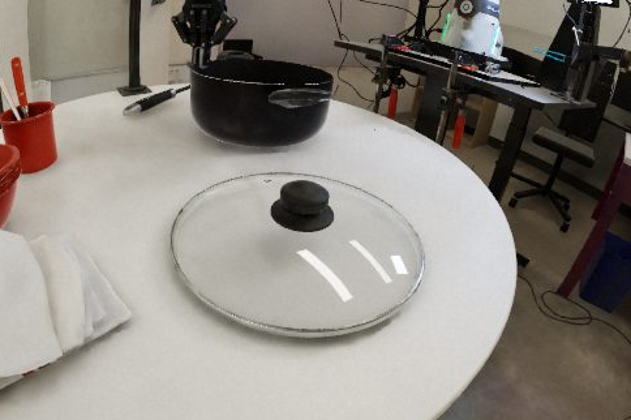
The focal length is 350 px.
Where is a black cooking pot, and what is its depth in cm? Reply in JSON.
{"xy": [265, 103], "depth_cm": 47.4}
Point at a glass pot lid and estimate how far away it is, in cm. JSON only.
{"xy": [301, 235], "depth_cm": 29.8}
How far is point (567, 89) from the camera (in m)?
0.793
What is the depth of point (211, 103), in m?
0.483
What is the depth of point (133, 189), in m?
0.378
